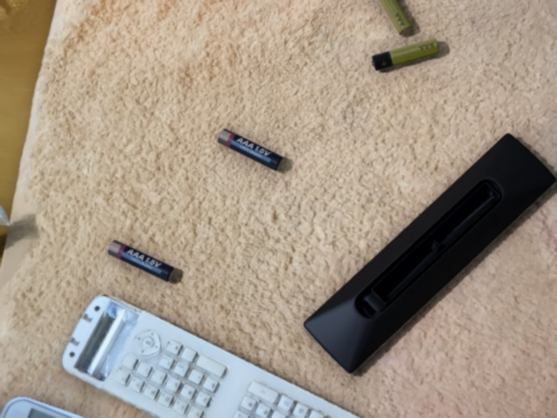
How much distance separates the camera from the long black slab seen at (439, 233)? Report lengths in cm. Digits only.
118.1
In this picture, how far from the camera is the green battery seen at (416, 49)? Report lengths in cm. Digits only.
120.9
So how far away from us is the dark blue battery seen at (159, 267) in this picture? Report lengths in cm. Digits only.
118.8
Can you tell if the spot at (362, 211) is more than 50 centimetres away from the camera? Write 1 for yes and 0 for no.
1
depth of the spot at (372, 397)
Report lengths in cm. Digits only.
116.6
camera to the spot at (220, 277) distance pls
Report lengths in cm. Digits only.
119.4
